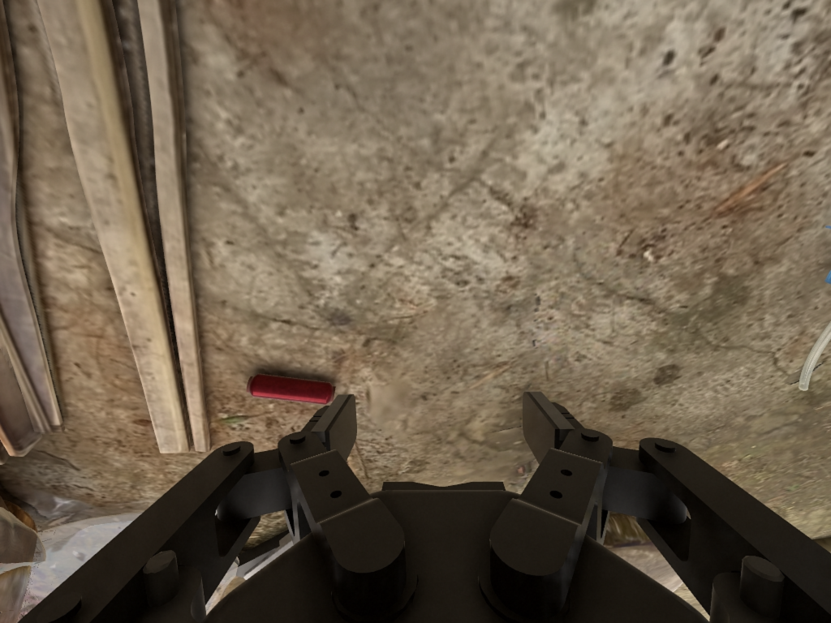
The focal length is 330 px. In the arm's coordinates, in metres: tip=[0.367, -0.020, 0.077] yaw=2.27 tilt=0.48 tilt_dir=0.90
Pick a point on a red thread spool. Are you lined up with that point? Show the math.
Red thread spool: pixel (262, 390)
Spot straight below the gripper: (422, 318)
Error right in the picture ~ -0.108 m
Error up in the picture ~ -0.035 m
Picture right, in the arm's axes = (cos(yaw), sin(yaw)) = (cos(2.27), sin(2.27)) = (-0.644, 0.765)
Picture up, in the arm's axes = (-sin(yaw), cos(yaw)) = (-0.765, -0.644)
Move = error right * picture right + error up * picture up = -0.108 * (-0.644, 0.765) + (-0.035) * (-0.765, -0.644) = (0.096, -0.060) m
New position = tip + move = (0.367, -0.020) + (0.096, -0.060) = (0.463, -0.080) m
Distance to move = sqrt(0.096**2 + (-0.060)**2) = 0.113 m
Lined up (within 0.02 m)? 0.113 >= 0.02, so no
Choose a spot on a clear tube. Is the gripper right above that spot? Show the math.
Clear tube: pixel (822, 341)
Spot straight below the gripper: (422, 318)
Error right in the picture ~ 0.303 m
Error up in the picture ~ -0.052 m
Picture right, in the arm's axes = (cos(yaw), sin(yaw)) = (cos(2.27), sin(2.27)) = (-0.644, 0.765)
Picture up, in the arm's axes = (-sin(yaw), cos(yaw)) = (-0.765, -0.644)
Move = error right * picture right + error up * picture up = 0.303 * (-0.644, 0.765) + (-0.052) * (-0.765, -0.644) = (-0.155, 0.265) m
New position = tip + move = (0.367, -0.020) + (-0.155, 0.265) = (0.212, 0.245) m
Distance to move = sqrt((-0.155)**2 + 0.265**2) = 0.307 m
Lined up (within 0.02 m)? 0.307 >= 0.02, so no
